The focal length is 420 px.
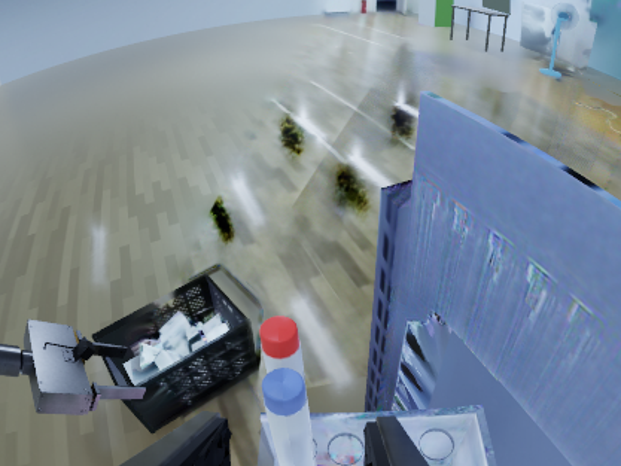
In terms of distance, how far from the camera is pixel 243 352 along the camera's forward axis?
5.047ft

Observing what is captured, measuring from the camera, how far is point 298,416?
0.092 m

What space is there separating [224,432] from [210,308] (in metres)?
1.771

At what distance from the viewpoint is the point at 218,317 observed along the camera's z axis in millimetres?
1694

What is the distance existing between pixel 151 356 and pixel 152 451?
5.079 ft

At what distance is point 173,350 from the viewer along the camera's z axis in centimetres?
147.9

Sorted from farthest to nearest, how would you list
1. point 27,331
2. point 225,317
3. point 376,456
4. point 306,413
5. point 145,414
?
point 225,317
point 145,414
point 27,331
point 306,413
point 376,456

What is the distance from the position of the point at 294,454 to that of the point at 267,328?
0.117 ft

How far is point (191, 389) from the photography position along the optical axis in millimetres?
1439

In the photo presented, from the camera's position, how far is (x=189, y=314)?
1709mm

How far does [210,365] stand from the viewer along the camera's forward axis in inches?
57.06

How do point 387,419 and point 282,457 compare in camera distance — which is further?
point 282,457

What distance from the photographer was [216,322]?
1.674 meters

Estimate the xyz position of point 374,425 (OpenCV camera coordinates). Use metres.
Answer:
(0.012, 0.037, 0.074)

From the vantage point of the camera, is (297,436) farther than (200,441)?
Yes

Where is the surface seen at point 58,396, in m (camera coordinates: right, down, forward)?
(-0.353, 0.219, 0.483)

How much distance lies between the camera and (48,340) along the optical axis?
1.844 ft

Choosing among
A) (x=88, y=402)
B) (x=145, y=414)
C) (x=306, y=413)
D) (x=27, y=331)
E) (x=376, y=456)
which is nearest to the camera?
(x=376, y=456)

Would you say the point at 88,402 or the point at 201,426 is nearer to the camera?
the point at 201,426

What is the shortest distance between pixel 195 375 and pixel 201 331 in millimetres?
281

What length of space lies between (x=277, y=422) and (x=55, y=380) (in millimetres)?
563

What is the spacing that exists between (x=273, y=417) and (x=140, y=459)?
0.150 ft

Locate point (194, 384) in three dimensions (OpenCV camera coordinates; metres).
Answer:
(-0.433, 0.550, 1.439)
